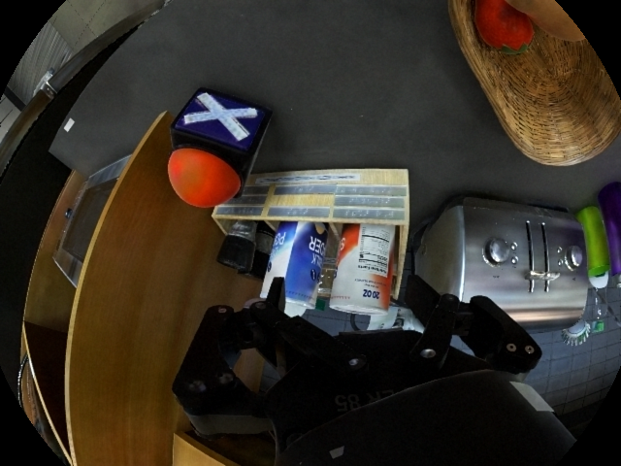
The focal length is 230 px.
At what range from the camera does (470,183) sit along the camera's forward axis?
0.281 meters

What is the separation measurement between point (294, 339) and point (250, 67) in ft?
0.789

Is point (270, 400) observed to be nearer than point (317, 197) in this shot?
Yes

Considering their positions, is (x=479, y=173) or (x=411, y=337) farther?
(x=479, y=173)

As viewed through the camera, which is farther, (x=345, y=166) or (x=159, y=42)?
(x=345, y=166)

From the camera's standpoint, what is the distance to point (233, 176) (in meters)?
0.226

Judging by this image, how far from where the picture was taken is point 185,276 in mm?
314

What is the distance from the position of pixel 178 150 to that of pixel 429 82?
0.841 ft

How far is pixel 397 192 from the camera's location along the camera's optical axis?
0.899 feet

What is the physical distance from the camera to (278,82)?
8.04 inches

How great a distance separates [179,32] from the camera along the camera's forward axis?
0.144m

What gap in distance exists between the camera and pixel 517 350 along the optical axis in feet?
0.189

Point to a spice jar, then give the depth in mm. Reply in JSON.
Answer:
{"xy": [239, 244], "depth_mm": 337}

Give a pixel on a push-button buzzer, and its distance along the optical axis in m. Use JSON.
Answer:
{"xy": [214, 167], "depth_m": 0.207}

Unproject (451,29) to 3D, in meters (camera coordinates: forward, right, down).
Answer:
(0.111, 0.114, -0.164)

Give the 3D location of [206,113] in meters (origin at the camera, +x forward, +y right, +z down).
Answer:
(0.198, -0.106, -0.122)

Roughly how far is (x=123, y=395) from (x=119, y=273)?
0.167 meters

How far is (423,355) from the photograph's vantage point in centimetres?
6.3

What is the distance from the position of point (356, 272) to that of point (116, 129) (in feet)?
1.519
